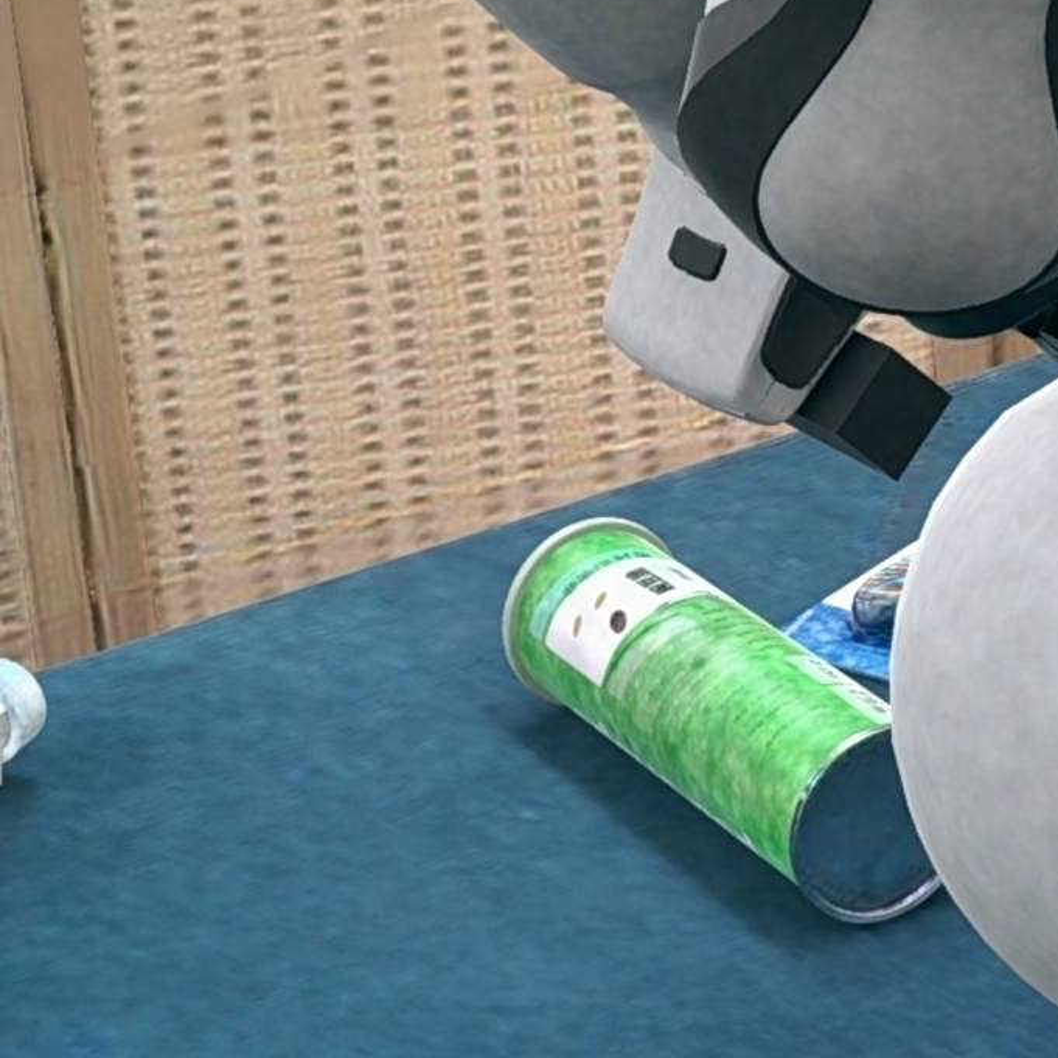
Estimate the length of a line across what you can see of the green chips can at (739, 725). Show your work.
Actual size ≈ 6.3 cm
Endpoints: (683, 796), (803, 647)
Size in the image = √((803 - 683)² + (796 - 647)²) = 191 px
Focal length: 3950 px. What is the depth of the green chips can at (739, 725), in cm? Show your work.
Depth = focal length · actual size / size in the image = 3950 · 6.3 / 191 = 130.3 cm
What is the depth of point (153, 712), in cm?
143.6
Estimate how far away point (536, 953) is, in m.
1.256
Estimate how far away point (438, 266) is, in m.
2.048
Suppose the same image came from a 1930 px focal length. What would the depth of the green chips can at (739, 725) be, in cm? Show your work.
Depth = focal length · actual size / size in the image = 1930 · 6.3 / 191 = 63.7 cm
